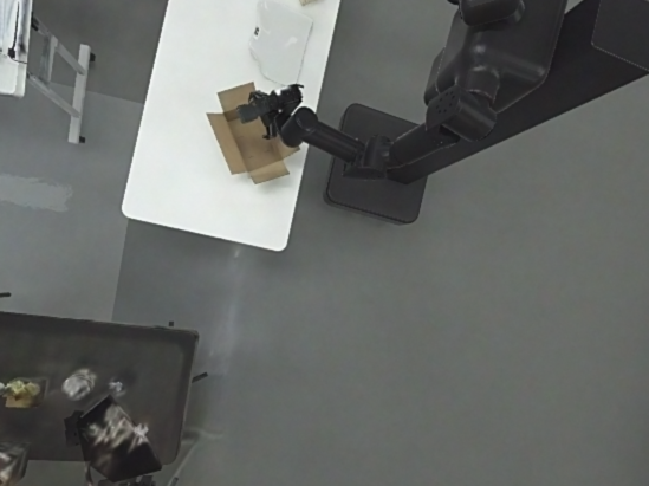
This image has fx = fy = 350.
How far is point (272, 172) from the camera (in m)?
1.229
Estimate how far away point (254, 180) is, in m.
1.203
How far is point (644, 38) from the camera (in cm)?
77.5
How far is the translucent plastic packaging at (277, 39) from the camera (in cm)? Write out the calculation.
Physical span ≈ 28.3 cm
Edges: (267, 78), (286, 6)
Span in the image = √((286 - 267)² + (78 - 6)²) = 74 px
Distance = focal length · physical span / span in the image = 350 · 28.3 / 74 = 133.9 cm
